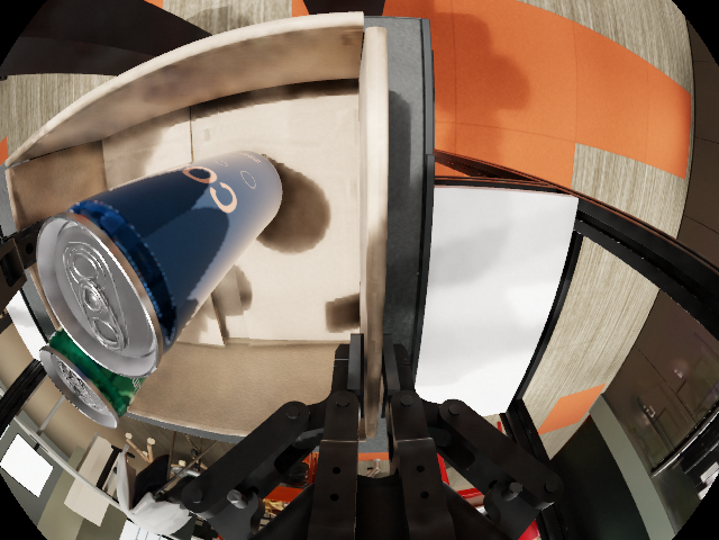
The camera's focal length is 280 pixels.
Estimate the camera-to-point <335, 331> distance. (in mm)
About 213 millimetres
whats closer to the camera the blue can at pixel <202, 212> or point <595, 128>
The blue can at pixel <202, 212>
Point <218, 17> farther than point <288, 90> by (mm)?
About 446 millimetres
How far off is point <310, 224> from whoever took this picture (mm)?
About 177 millimetres
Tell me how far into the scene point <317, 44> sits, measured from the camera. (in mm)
About 74 millimetres
